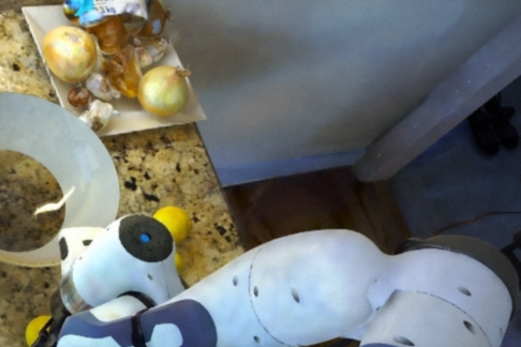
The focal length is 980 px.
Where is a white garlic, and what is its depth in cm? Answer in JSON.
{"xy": [98, 121], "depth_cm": 161.9}
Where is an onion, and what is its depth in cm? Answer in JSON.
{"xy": [64, 50], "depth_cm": 161.5}
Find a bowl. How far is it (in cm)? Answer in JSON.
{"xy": [1, 181], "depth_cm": 153.1}
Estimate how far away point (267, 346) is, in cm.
97.4
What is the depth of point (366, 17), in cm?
232.5
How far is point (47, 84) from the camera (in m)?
1.680
